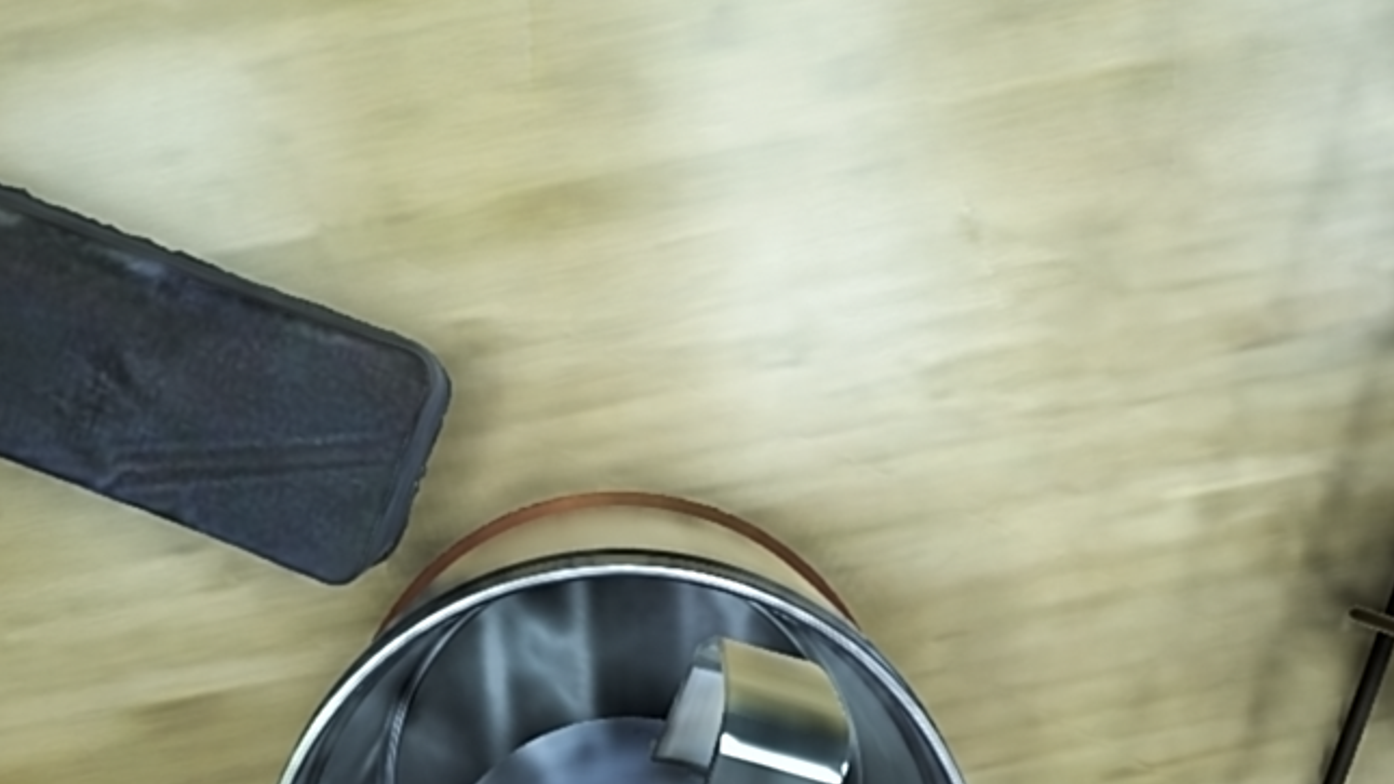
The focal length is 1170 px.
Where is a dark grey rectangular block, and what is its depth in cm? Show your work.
Location: (63, 312)
Edge pixels: (62, 481), (152, 240)
Apparent size = √((152 - 62)² + (481 - 240)²) = 257 px
True size ≈ 5.4 cm
Distance from the camera = focal length · true size / apparent size = 1170 · 5.4 / 257 = 24.6 cm
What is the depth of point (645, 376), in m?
0.257
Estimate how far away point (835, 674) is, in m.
0.232
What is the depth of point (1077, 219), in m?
0.254
